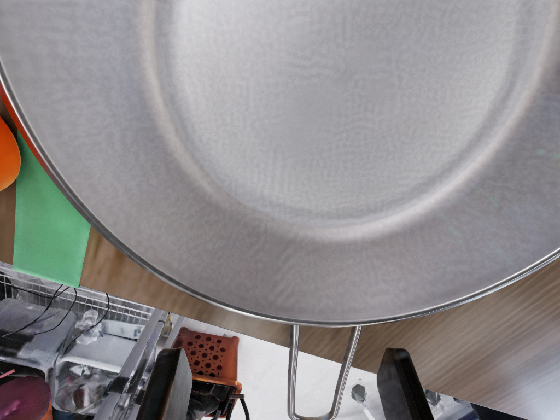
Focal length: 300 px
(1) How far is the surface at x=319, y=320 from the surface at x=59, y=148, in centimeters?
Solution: ~8.0cm
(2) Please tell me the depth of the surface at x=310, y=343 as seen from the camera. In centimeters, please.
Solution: ~13.8cm
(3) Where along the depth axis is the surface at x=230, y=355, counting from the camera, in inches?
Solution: ~47.4in
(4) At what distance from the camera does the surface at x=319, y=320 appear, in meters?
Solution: ~0.090m
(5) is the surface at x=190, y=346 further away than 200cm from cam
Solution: No
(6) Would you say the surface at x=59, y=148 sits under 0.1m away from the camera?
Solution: Yes
